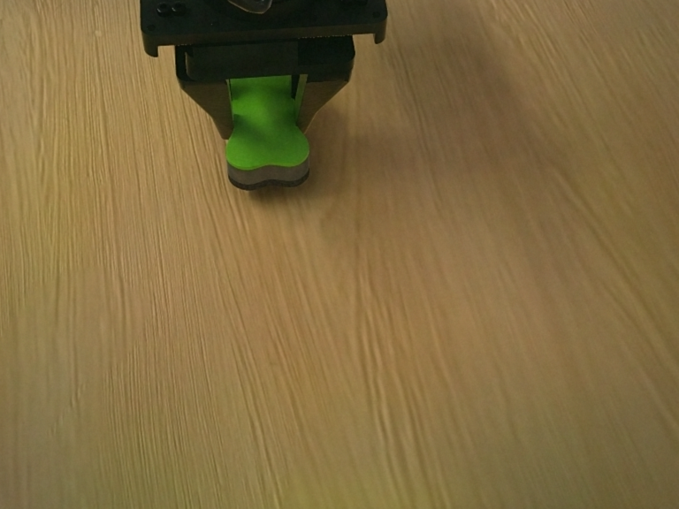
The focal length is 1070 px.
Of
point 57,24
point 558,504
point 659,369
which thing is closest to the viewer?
point 558,504

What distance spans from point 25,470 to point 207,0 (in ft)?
0.70

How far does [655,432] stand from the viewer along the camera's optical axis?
46.1 cm

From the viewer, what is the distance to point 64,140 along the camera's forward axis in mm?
549

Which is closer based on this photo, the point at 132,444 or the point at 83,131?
the point at 132,444

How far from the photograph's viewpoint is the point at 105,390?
47.5 cm

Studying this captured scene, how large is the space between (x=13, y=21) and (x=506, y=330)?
0.32 meters

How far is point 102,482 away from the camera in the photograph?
45.3 centimetres

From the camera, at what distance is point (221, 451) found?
45.9cm

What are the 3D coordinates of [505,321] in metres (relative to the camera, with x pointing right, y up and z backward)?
(0.076, -0.031, -0.491)

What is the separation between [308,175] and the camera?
53.6 centimetres

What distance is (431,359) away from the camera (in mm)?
481

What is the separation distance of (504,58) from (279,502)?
0.27 m

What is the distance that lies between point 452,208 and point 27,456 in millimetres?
228

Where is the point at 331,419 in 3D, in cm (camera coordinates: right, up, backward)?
(-0.4, -7.2, -46.6)

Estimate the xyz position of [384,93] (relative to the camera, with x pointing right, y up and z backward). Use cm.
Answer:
(2.4, 8.5, -56.3)

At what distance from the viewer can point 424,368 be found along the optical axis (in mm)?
479

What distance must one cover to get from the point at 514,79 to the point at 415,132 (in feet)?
0.21

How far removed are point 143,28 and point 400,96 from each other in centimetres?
17.1

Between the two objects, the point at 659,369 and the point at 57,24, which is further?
the point at 57,24

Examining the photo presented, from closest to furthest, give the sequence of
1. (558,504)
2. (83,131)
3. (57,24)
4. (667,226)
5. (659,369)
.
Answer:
(558,504) → (659,369) → (667,226) → (83,131) → (57,24)

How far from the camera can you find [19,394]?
475 millimetres
